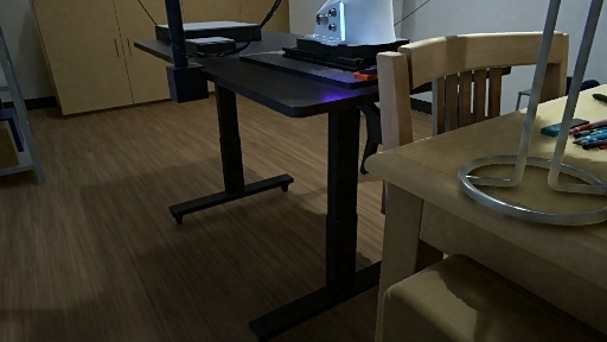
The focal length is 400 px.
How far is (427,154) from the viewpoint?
46.9cm

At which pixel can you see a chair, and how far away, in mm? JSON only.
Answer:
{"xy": [505, 52], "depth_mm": 713}

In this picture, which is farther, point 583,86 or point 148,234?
point 583,86

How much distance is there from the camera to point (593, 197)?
1.207 ft

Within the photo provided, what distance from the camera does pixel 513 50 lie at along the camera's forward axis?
2.365ft

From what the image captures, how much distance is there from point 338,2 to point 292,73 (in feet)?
0.57

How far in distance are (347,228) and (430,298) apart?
2.550ft

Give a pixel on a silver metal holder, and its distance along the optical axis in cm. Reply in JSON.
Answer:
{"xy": [477, 194], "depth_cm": 36.1}

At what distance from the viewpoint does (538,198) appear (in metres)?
0.37

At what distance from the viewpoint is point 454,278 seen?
38.5cm

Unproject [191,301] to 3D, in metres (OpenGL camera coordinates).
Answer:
(-0.369, -0.428, -1.324)

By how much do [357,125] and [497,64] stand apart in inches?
15.13

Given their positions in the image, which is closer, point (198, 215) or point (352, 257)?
point (352, 257)

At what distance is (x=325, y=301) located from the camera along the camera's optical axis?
1.20m

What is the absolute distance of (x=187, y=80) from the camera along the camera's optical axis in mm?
963

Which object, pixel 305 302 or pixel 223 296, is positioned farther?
pixel 223 296

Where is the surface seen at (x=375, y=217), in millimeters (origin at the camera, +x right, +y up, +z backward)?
(319, -208, -1789)

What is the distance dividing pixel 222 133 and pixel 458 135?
4.316 ft

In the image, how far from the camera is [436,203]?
1.340ft
